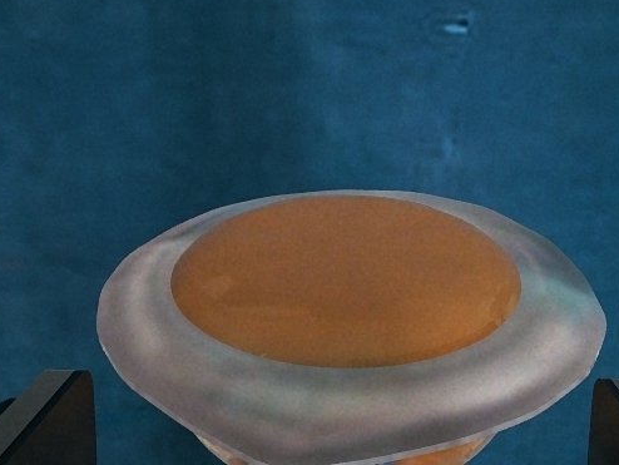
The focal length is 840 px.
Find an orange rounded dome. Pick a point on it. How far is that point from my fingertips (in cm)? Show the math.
Where the fingertips would meet: pixel (343, 411), depth ≈ 15.0 cm
Orange rounded dome: pixel (272, 306), depth ≈ 13.6 cm
Forward = object depth - fingertip depth = 13.6 - 15.0 = -1.4 cm
Right of the fingertips ≈ -1.1 cm
Down from the fingertips ≈ -2.0 cm
Total distance = √(forward² + right² + down²) = √((-1.4)² + (-1.1)² + (-2.0)²) = 2.7 cm
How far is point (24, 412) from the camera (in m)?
0.122
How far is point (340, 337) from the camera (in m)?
0.130
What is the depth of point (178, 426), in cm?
42.3
